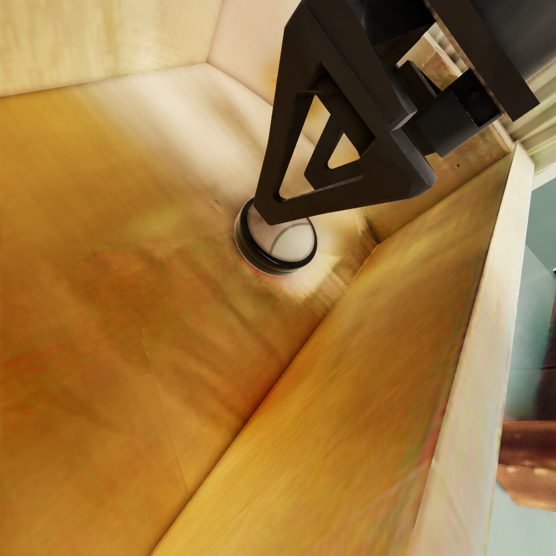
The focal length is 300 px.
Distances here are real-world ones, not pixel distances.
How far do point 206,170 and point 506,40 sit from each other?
0.153 meters

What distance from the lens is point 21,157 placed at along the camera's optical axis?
0.143 meters

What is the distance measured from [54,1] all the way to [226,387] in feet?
0.635

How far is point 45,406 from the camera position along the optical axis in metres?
0.110

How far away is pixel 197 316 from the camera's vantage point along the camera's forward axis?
0.491 feet

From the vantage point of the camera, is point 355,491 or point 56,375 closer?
point 355,491

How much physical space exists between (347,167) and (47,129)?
0.536 ft

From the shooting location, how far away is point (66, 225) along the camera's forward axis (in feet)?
0.456

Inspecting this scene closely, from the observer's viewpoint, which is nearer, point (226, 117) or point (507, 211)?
point (507, 211)

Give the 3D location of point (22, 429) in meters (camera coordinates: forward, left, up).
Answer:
(0.104, 0.089, -0.053)

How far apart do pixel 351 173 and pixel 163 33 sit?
149 millimetres

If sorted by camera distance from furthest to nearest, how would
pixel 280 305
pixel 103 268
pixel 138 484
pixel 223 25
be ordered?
1. pixel 223 25
2. pixel 280 305
3. pixel 103 268
4. pixel 138 484

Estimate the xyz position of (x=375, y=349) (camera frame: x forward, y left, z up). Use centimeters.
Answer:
(9.9, -3.2, -2.4)

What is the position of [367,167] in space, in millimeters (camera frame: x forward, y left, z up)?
(99, -30, 36)

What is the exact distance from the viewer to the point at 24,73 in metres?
0.150

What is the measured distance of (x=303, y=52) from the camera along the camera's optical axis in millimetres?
91

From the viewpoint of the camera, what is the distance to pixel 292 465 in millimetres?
82

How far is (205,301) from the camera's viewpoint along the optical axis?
0.155 meters

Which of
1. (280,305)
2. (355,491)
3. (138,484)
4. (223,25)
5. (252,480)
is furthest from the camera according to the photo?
(223,25)

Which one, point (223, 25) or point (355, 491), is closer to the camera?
point (355, 491)

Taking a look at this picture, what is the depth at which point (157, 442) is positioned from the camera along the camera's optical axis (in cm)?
12.0

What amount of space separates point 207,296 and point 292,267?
50 millimetres

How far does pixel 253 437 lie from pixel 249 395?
27 millimetres
